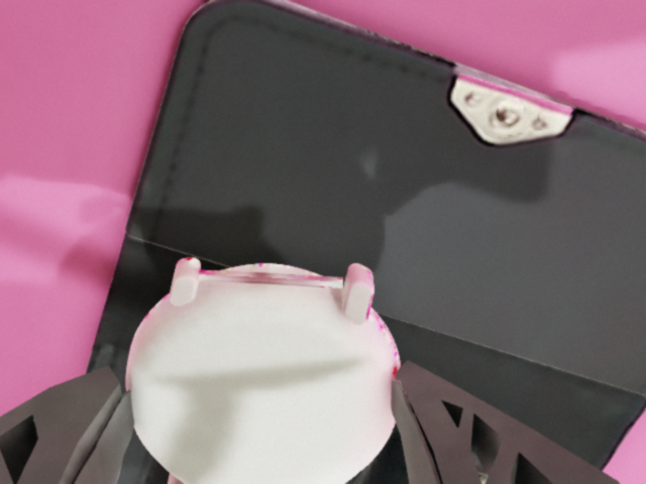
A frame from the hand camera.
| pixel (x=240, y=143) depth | 154 millimetres. |
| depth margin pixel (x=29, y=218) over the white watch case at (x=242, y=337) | 36 millimetres. |
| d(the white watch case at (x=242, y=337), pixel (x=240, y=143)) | 39 millimetres. |
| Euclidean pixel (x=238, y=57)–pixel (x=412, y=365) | 56 millimetres. |
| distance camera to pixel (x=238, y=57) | 146 millimetres. |
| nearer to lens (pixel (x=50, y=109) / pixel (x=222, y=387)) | Pixel (x=222, y=387). |
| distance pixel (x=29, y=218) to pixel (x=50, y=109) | 22 millimetres. |
